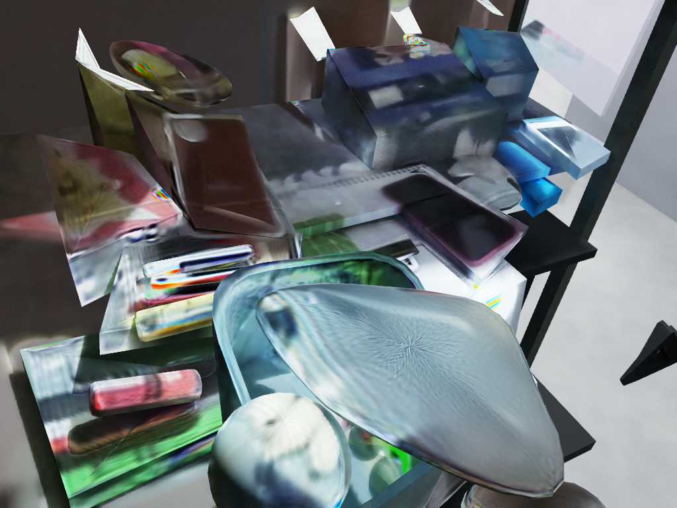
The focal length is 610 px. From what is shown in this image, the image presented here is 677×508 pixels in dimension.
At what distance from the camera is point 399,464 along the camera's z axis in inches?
12.86

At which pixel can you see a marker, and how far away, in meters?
(167,317), 0.409 meters

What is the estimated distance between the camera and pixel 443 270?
1.889 ft

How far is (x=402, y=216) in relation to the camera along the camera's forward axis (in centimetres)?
69.0

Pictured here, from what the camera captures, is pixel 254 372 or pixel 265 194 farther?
pixel 265 194

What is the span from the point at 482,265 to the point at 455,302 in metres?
0.37

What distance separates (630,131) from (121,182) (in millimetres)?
665

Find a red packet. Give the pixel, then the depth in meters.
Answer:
(99,188), 0.470 meters

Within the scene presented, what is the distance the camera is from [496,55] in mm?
854

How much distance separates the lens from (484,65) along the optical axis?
2.725 feet

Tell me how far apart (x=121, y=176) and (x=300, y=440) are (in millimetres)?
324

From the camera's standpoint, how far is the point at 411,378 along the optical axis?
250 millimetres

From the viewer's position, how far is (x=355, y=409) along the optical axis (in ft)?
0.80

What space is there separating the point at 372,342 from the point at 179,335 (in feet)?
0.67

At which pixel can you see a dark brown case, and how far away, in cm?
(233,194), 51.8 cm

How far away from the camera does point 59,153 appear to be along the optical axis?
0.49 meters

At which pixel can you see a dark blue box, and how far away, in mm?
(459, 116), 745 mm

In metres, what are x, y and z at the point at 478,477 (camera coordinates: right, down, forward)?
(0.051, 0.081, 0.220)

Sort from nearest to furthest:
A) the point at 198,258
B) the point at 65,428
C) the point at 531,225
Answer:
1. the point at 65,428
2. the point at 198,258
3. the point at 531,225

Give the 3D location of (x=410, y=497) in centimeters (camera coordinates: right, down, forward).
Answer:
(3.3, 11.1, 27.5)

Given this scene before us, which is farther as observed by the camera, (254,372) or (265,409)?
(254,372)
